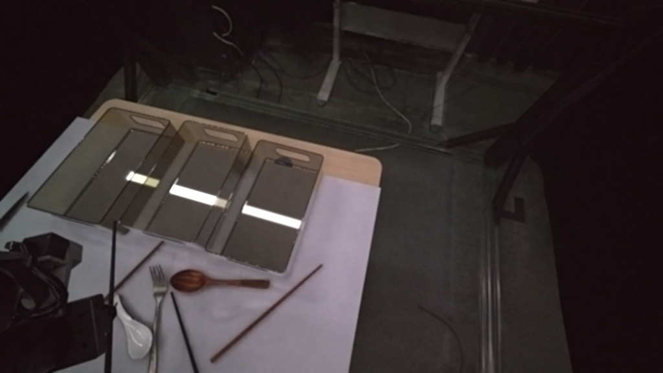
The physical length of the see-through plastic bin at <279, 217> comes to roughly 26.9 centimetres.
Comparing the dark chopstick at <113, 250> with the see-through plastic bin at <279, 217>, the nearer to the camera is the dark chopstick.
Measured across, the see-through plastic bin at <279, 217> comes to 16.2 centimetres.
